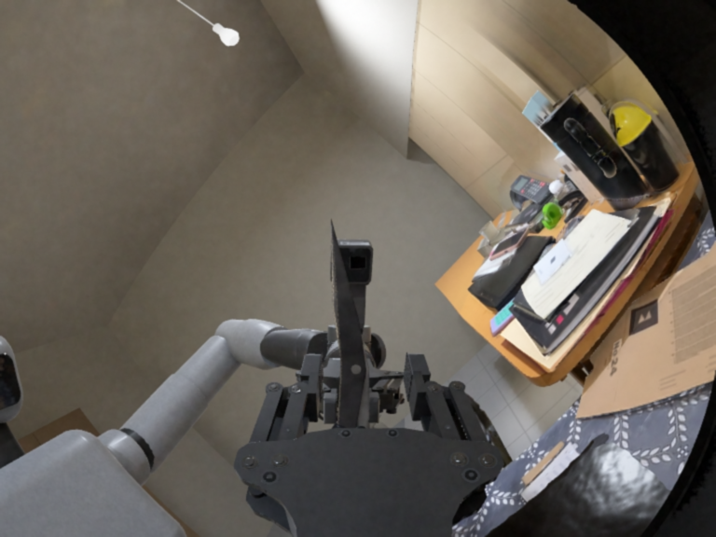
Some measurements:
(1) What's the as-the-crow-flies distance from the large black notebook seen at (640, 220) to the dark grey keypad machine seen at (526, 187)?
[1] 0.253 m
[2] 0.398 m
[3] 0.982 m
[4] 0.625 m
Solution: 4
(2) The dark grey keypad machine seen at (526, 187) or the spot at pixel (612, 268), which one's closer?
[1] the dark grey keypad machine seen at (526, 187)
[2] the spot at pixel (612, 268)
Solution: 2
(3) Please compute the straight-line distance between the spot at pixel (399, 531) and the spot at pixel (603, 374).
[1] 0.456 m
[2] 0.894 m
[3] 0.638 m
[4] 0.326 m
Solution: 1
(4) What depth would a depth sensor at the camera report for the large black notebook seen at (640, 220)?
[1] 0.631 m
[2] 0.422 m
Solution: 2
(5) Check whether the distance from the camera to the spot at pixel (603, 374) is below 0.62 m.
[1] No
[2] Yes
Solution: 2
